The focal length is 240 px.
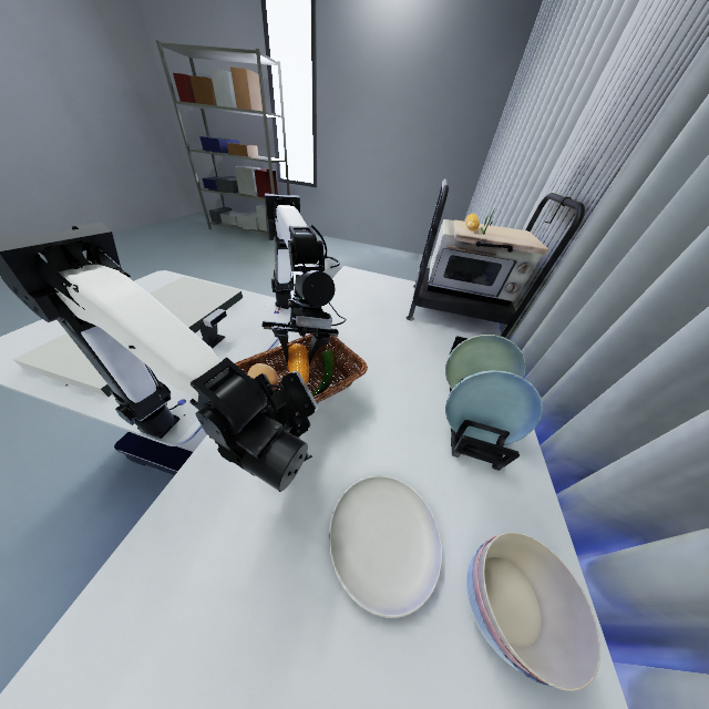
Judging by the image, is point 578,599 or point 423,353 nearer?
point 578,599

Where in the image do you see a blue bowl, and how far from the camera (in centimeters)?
(499, 649), 29.7 centimeters

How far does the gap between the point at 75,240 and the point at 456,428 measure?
0.698 m

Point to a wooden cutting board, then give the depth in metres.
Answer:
[502, 238], 0.764 metres

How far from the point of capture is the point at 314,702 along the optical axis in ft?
0.972

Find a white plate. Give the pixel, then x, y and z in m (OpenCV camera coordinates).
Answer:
(378, 557), at (0.040, 0.344, 0.404)

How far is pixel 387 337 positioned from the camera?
880 mm

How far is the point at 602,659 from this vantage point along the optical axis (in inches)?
13.60

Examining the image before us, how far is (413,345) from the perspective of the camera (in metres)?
0.861

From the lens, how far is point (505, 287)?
86.3cm

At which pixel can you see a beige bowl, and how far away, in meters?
(562, 657), 0.303 meters

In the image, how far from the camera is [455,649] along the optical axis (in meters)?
0.339

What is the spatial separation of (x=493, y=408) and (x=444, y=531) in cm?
28.0

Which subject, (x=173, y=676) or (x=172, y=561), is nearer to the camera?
(x=173, y=676)

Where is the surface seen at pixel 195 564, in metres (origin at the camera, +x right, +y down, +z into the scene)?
(-0.252, 0.333, 0.379)

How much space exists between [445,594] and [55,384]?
0.981 metres

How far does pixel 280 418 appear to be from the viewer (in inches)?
13.78

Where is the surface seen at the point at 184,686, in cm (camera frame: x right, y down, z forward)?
(-21.1, 41.2, 29.6)

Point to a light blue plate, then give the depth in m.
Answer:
(487, 406), 0.558 m

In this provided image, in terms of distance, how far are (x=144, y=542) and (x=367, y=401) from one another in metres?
0.494

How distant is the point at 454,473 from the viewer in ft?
1.729

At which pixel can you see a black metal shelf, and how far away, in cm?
[474, 306], 89.7 cm

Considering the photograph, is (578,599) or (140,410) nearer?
(578,599)
